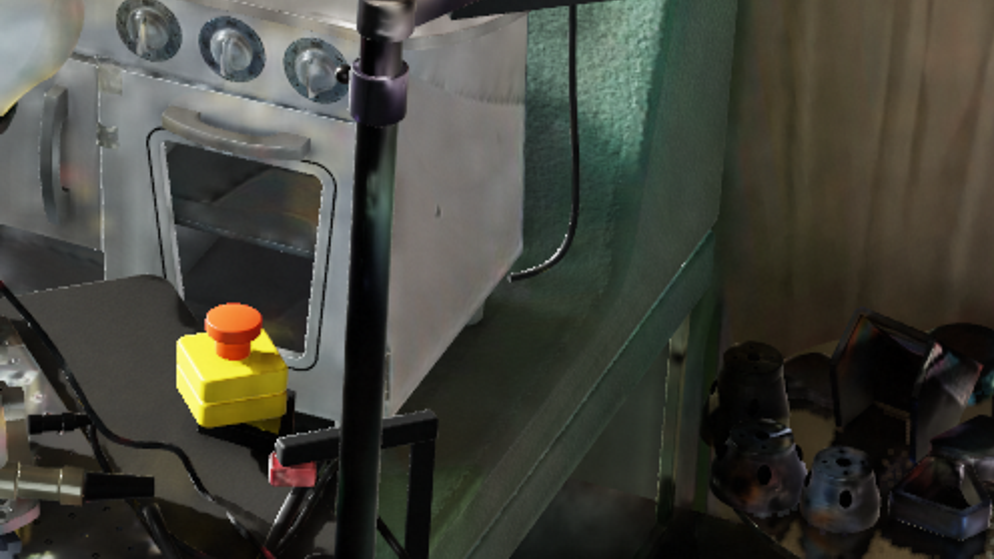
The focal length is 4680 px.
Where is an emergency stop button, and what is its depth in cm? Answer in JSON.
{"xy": [233, 349], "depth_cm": 333.5}
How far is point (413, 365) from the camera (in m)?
3.91
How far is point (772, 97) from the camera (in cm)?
439.5
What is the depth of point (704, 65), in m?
4.29
